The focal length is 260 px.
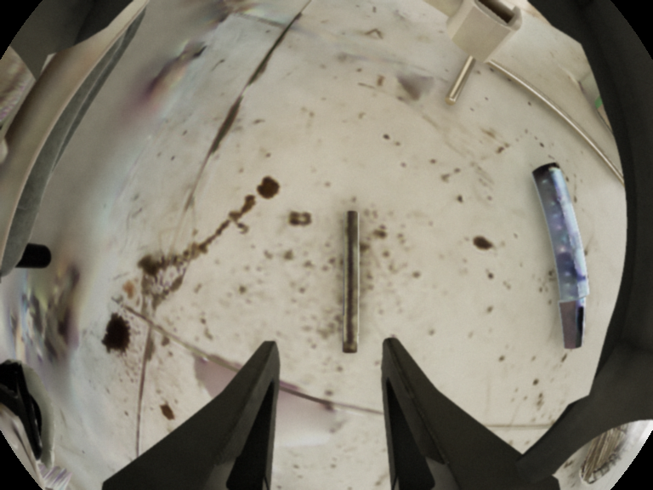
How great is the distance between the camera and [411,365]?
7.4 cm

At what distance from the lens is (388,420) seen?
0.077 metres

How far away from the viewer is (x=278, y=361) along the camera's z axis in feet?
0.315

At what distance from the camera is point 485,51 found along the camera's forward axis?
0.075m

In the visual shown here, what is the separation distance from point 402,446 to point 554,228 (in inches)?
6.90

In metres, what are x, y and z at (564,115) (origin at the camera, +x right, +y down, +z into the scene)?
(0.244, -0.133, 0.159)

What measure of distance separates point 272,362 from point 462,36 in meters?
0.158

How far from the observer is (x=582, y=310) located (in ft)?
0.380

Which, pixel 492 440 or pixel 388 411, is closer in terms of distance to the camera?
pixel 492 440

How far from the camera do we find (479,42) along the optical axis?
73 mm

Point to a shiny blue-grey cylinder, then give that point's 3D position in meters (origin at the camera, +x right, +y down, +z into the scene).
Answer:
[573, 270], at (0.173, 0.018, 0.122)

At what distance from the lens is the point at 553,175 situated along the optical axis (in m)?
0.134

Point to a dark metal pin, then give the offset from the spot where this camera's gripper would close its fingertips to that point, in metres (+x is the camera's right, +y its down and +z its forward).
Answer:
(351, 271), offset (0.013, -0.026, 0.049)

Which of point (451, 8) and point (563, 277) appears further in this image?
point (563, 277)

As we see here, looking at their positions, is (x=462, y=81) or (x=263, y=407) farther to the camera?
(x=462, y=81)

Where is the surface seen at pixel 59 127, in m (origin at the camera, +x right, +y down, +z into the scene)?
(-0.176, -0.078, 0.091)

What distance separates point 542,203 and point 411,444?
0.607ft

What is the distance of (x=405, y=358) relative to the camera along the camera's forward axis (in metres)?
0.078

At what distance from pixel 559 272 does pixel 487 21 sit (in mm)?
169
